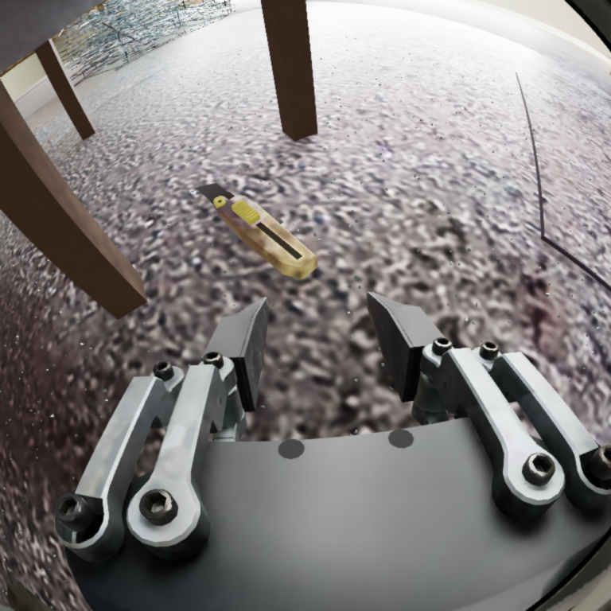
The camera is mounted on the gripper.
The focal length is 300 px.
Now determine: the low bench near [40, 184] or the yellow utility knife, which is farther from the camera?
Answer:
The yellow utility knife.
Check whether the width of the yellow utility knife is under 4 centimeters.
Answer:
Yes.
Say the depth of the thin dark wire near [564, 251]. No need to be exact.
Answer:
19 centimeters.
